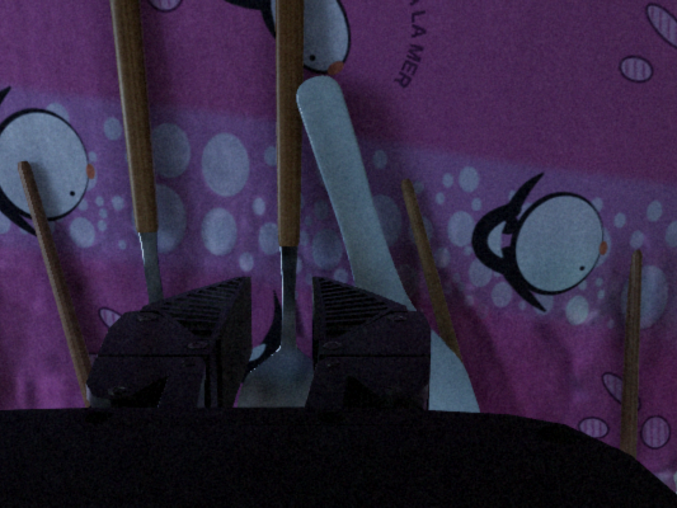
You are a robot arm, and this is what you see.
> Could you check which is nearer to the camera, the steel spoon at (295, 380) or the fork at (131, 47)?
fork
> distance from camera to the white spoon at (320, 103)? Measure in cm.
20
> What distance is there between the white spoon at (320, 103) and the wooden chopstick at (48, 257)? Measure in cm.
12
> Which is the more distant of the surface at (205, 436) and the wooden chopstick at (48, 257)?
wooden chopstick at (48, 257)
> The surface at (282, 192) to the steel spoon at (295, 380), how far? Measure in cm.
8
